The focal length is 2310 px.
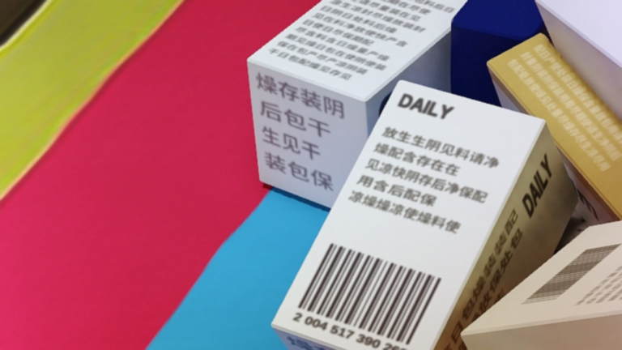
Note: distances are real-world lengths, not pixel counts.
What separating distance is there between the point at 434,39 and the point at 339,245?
9.7cm

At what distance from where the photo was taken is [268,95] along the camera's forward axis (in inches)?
24.29

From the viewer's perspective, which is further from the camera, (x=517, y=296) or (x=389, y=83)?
(x=389, y=83)

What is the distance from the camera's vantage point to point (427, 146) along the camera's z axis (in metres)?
0.545

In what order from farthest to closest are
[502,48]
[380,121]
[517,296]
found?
[502,48], [380,121], [517,296]

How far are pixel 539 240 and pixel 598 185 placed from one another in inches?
0.81

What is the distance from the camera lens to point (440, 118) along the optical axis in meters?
0.547

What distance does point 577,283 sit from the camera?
503 mm

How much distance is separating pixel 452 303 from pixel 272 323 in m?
0.043

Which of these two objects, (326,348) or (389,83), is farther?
(389,83)

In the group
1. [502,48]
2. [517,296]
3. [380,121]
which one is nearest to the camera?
[517,296]

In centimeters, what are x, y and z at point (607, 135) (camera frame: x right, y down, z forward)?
(7.2, -0.9, 55.7)

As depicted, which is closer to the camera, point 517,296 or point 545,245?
point 517,296

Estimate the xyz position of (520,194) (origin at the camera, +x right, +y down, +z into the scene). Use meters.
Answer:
(0.049, 0.005, 0.537)

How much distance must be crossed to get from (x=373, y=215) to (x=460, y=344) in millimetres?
37

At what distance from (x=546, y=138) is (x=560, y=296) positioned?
0.053m

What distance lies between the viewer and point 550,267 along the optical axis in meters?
0.525

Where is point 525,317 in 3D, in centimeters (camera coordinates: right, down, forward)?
(4.6, 3.1, 49.9)

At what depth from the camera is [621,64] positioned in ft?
1.743

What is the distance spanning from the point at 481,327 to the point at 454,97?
0.217ft

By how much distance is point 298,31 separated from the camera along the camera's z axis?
0.624 m

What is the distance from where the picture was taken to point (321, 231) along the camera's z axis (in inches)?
21.33

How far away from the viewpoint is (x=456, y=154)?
54.1cm
